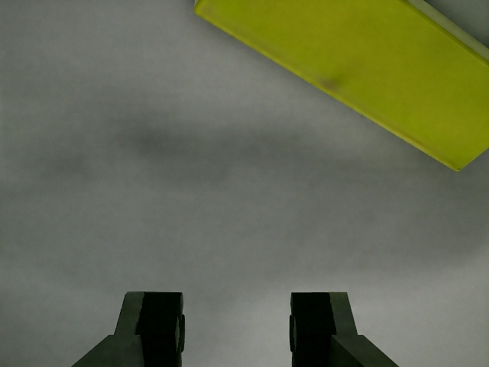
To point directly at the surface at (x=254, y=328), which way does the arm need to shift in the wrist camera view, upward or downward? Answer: down
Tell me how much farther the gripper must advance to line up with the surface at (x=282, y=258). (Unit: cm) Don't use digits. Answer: five centimetres
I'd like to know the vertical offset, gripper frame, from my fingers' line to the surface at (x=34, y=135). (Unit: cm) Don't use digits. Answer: up: three centimetres
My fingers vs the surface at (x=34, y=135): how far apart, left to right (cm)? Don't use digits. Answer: left: six centimetres
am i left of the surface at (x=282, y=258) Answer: yes
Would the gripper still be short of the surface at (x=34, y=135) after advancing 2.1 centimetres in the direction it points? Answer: yes
